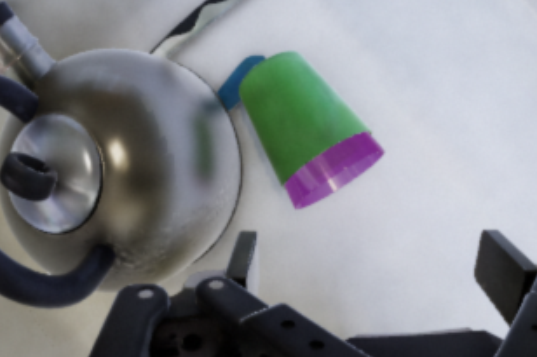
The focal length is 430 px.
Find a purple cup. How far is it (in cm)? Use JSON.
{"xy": [333, 173], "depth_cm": 26.7}
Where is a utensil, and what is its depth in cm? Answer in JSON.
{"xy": [187, 30], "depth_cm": 35.3}
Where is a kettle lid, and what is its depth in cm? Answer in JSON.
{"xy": [46, 159], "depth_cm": 22.2}
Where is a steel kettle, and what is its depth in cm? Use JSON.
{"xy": [136, 232], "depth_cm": 24.2}
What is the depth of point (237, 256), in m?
0.13
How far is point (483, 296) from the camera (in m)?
0.33
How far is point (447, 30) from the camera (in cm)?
24.2
